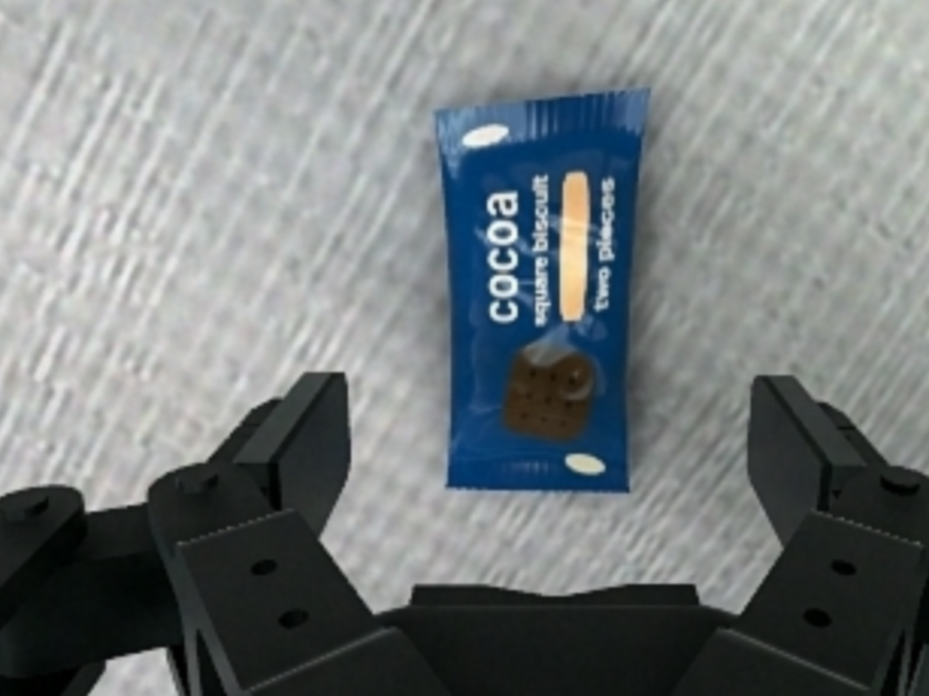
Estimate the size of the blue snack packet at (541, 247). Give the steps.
True size ~ 11.4 cm
Endpoints: (541, 100), (541, 489)
Size in the image = 489 - 100 = 389 px
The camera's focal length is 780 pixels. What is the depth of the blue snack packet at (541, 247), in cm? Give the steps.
Depth = focal length * true size / size in the image = 780 * 11.4 / 389 = 22.9 cm
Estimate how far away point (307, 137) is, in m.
0.213
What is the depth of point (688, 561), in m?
0.249
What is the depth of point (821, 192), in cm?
22.3
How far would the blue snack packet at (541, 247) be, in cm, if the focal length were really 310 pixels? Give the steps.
Depth = focal length * true size / size in the image = 310 * 11.4 / 389 = 9.1 cm
